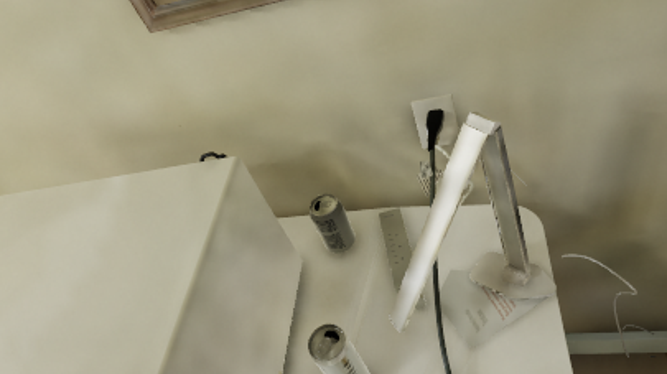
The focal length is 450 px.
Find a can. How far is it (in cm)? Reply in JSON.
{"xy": [331, 229], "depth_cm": 85.7}
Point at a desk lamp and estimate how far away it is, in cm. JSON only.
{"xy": [471, 142], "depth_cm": 51.6}
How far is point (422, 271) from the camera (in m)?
0.59
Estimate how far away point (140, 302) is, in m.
0.56
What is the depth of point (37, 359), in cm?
54.0
